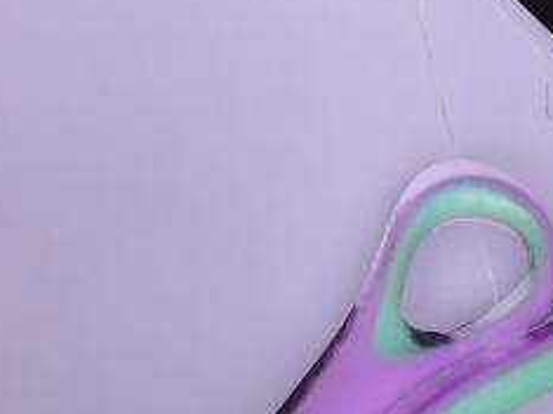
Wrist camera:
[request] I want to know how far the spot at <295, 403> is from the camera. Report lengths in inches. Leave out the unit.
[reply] 8.7
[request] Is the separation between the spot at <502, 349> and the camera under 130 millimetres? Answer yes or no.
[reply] no
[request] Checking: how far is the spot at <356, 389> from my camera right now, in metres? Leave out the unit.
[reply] 0.222
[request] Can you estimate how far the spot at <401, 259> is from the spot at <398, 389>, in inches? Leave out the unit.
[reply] 1.0
